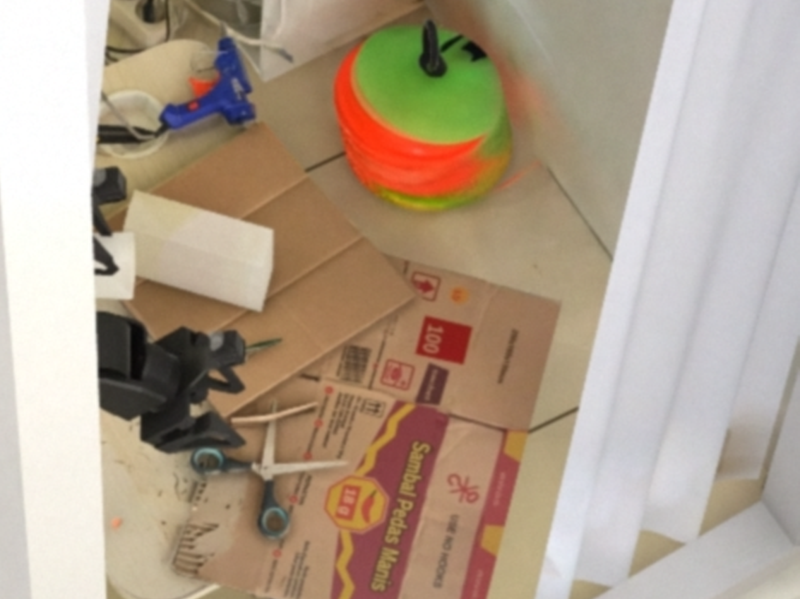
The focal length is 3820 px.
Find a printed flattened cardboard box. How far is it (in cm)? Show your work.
Location: (400, 403)
Endpoints: (241, 408), (515, 482)
Apparent size = √((515 − 241)² + (482 − 408)²) = 284 px
Real size ≈ 28.3 cm
Distance = focal length × real size / apparent size = 3820 × 28.3 / 284 = 380.7 cm
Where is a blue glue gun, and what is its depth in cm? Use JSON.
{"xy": [230, 83], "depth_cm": 399.5}
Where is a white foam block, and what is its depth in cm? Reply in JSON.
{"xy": [170, 242], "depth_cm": 385.2}
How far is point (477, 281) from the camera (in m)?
3.90
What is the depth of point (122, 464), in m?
3.83
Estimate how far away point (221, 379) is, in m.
3.86
